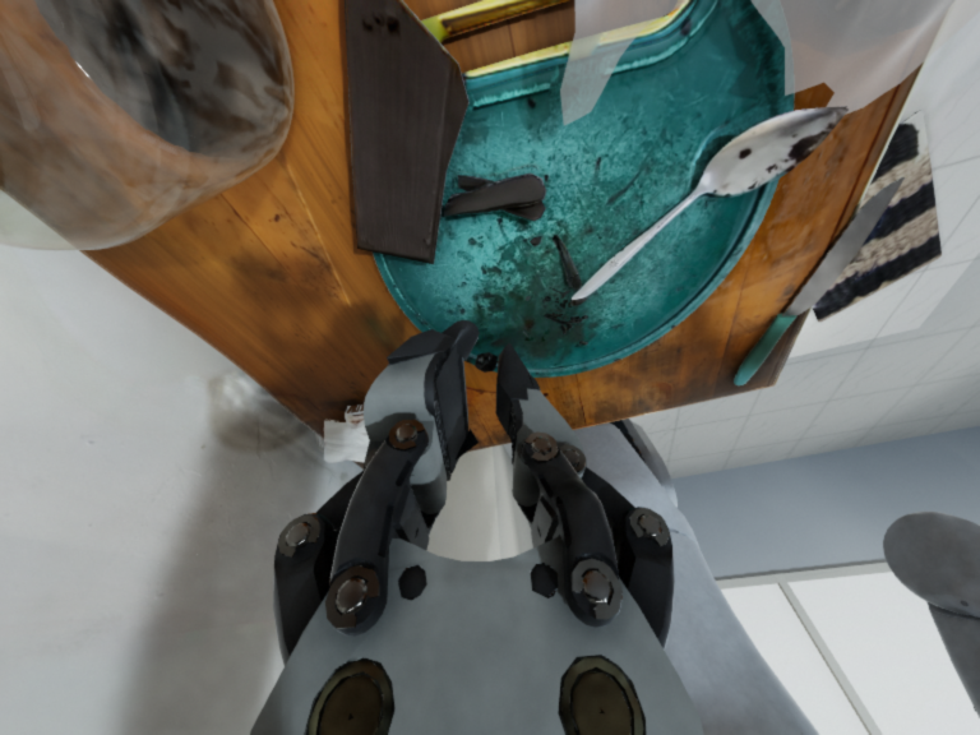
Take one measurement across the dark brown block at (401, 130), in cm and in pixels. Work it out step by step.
Physical size ≈ 6.5 cm
Opposite edges: (350, 133), (460, 128)
Size in the image = √((460 - 350)² + (133 - 128)²) = 110 px
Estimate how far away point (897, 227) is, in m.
1.039
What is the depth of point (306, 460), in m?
0.448
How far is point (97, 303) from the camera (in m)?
0.275
